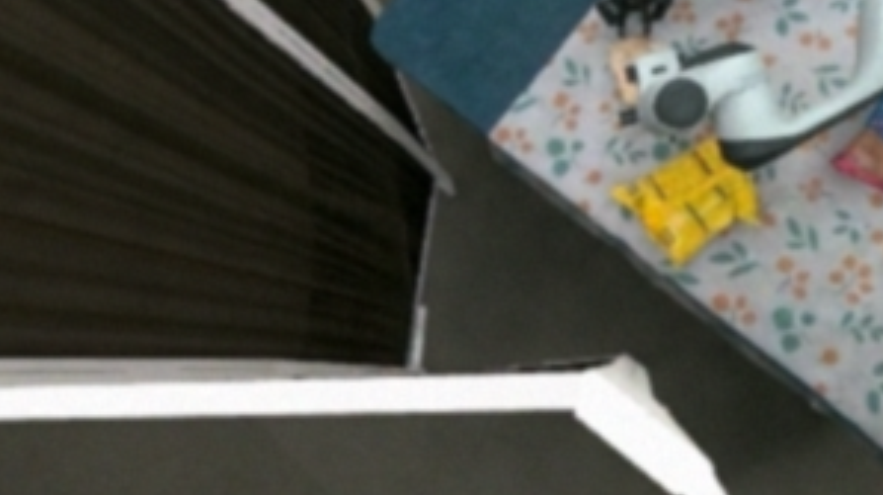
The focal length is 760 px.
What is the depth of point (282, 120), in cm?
113.7
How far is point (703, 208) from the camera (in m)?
1.247
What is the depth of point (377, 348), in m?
1.639
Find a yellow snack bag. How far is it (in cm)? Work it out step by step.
Location: (674, 217)
Opposite edges: (670, 163), (708, 236)
Apparent size = sqrt((708 - 670)^2 + (236 - 163)^2) = 82 px
True size ≈ 14.1 cm
Distance = focal length * true size / apparent size = 760 * 14.1 / 82 = 130.7 cm
